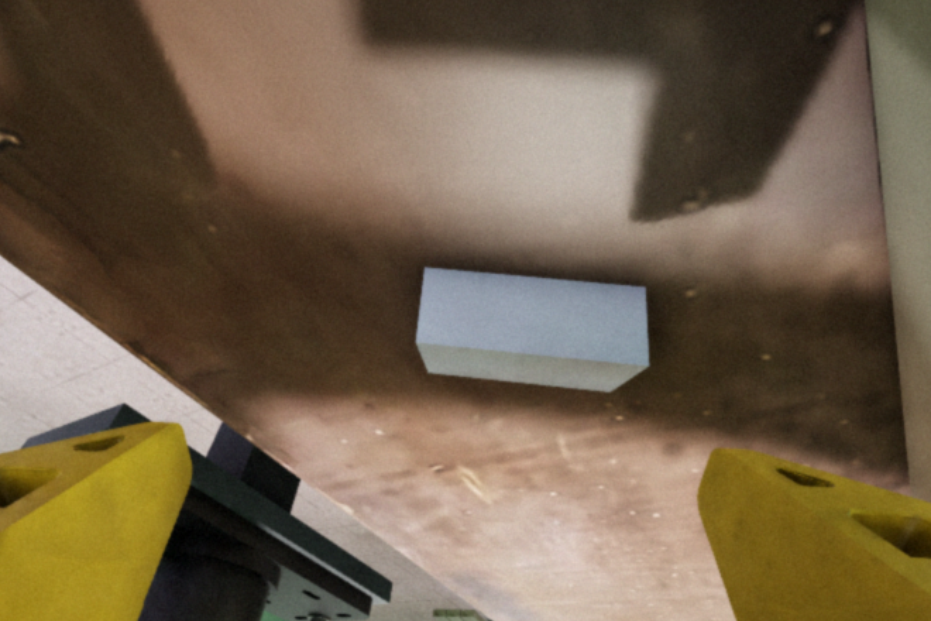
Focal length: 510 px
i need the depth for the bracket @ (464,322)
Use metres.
I'd say 0.127 metres.
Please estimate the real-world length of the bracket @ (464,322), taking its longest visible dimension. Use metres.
0.055 metres or so.
